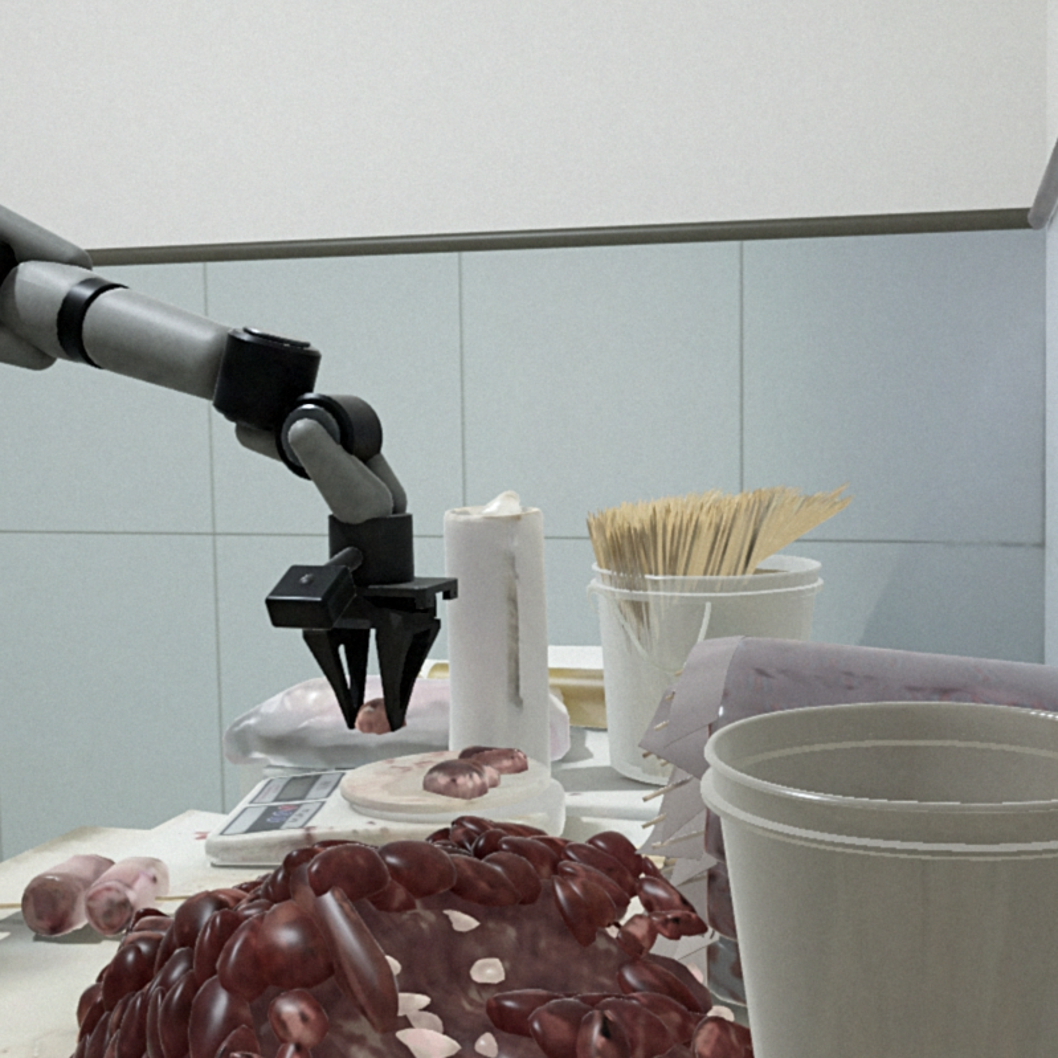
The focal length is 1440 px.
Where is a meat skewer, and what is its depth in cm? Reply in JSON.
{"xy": [99, 894], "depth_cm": 81.4}
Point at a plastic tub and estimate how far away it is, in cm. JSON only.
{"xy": [907, 1049], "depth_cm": 51.1}
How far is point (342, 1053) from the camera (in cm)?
56.6
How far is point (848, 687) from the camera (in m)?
0.727
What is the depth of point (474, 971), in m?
0.656
